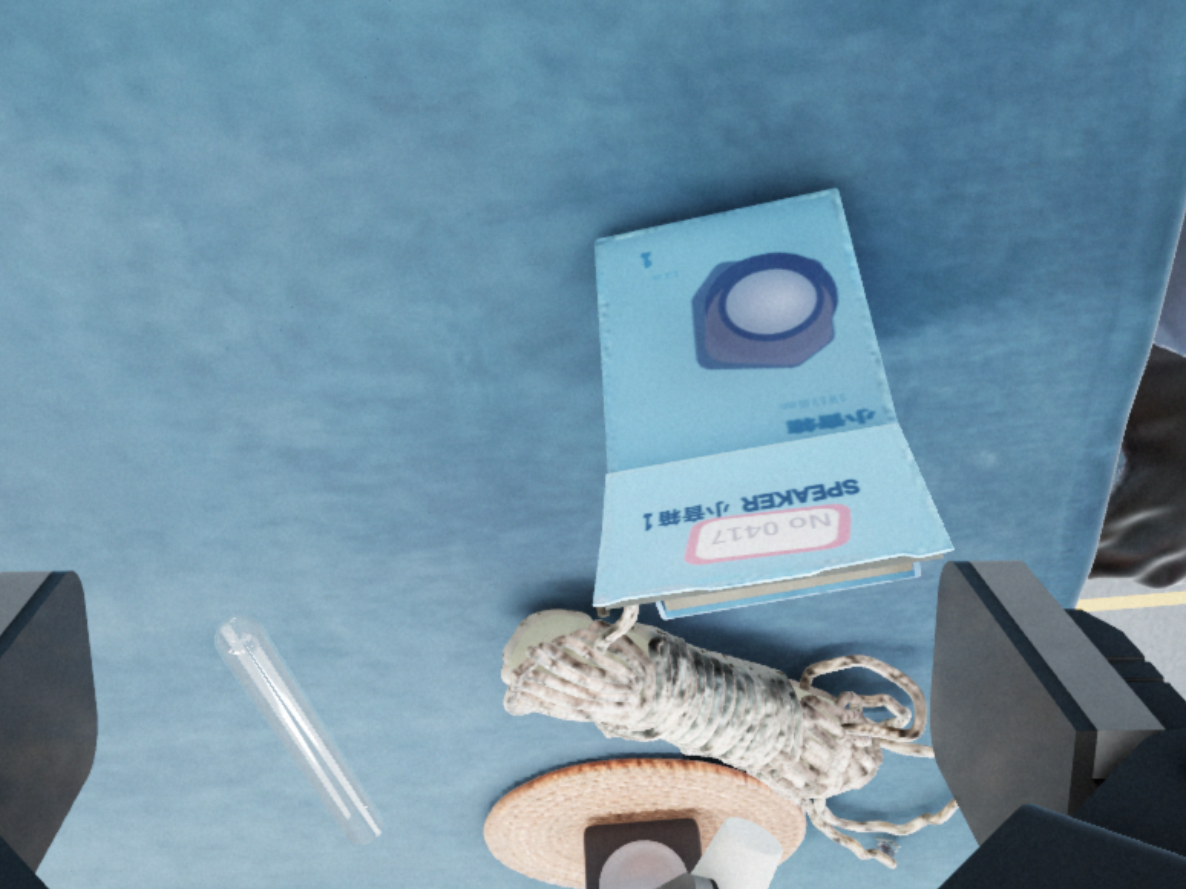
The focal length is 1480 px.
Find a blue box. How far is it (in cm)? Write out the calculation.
Location: (750, 301)
Edges: (696, 217), (778, 600)
Span in pixels = √((778 − 696)² + (600 − 217)²) = 392 px
Physical span ≈ 10.7 cm
Depth = focal length × physical span ÷ span in pixels = 1480 × 10.7 ÷ 392 = 40.4 cm
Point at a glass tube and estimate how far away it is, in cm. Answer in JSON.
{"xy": [337, 794], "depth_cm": 67.0}
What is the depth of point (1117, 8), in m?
0.354
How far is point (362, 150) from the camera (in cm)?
39.2
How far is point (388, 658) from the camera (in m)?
0.609
